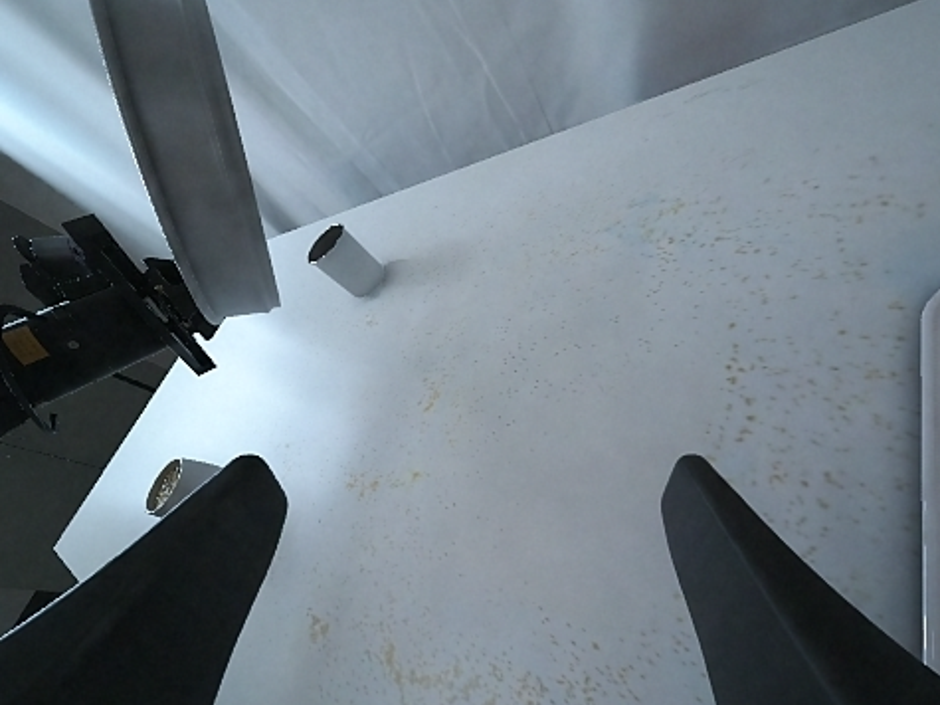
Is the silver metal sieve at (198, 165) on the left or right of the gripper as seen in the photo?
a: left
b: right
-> a: left
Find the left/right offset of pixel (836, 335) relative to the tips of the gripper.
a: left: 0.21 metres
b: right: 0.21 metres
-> b: right: 0.21 metres
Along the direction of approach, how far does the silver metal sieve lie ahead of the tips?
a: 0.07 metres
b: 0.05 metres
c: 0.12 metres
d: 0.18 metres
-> d: 0.18 metres
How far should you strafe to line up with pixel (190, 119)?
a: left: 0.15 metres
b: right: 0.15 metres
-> a: left: 0.15 metres
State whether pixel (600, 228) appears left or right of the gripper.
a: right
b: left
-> a: right
